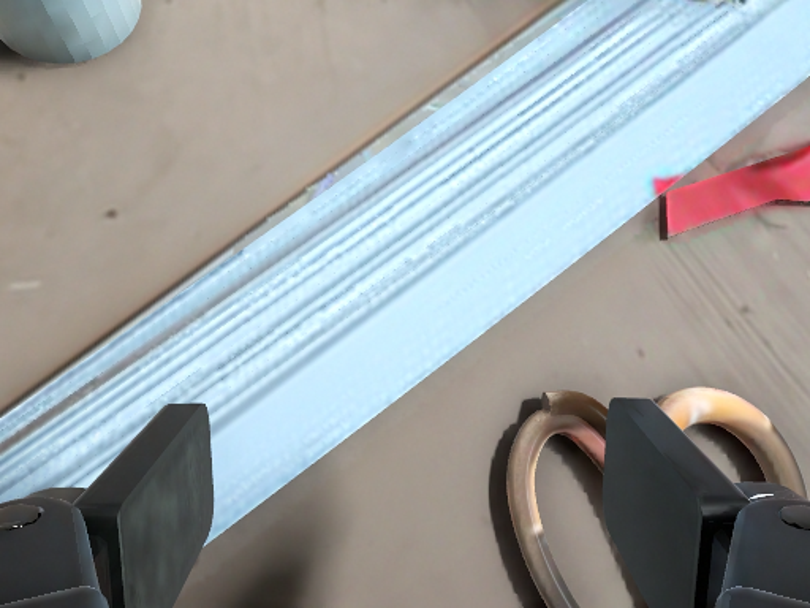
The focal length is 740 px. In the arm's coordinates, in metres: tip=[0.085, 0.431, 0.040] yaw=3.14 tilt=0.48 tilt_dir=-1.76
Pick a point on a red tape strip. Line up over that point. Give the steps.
Red tape strip: at (711, 201)
Spot straight below the gripper: (384, 463)
Offset right in the image: about 0.091 m
Offset up in the image: about 0.071 m
Image right, in the arm's axes = (cos(yaw), sin(yaw)) = (cos(3.14), sin(3.14)) = (-1.000, 0.002)
Image up, in the arm's axes = (-sin(yaw), cos(yaw)) = (-0.002, -1.000)
Move = offset right * image right + offset up * image up = 0.091 * (-1.000, 0.002) + 0.071 * (-0.002, -1.000) = (-0.091, -0.071) m
New position = tip + move = (0.085, 0.431) + (-0.091, -0.071) = (-0.006, 0.360) m
Distance to move = sqrt((-0.091)^2 + (-0.071)^2) = 0.115 m
Lined up before the move (within 0.02 m)? 0.115 >= 0.02, so no
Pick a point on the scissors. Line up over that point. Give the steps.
Scissors: at (586, 420)
Spot straight below the gripper: (384, 463)
Offset right in the image: about 0.049 m
Offset up in the image: about 0.010 m
Image right, in the arm's axes = (cos(yaw), sin(yaw)) = (cos(3.14), sin(3.14)) = (-1.000, 0.002)
Image up, in the arm's axes = (-sin(yaw), cos(yaw)) = (-0.002, -1.000)
Move = offset right * image right + offset up * image up = 0.049 * (-1.000, 0.002) + 0.010 * (-0.002, -1.000) = (-0.049, -0.010) m
New position = tip + move = (0.085, 0.431) + (-0.049, -0.010) = (0.036, 0.421) m
Distance to move = sqrt((-0.049)^2 + (-0.010)^2) = 0.050 m
Lined up before the move (within 0.02 m)? 0.050 >= 0.02, so no
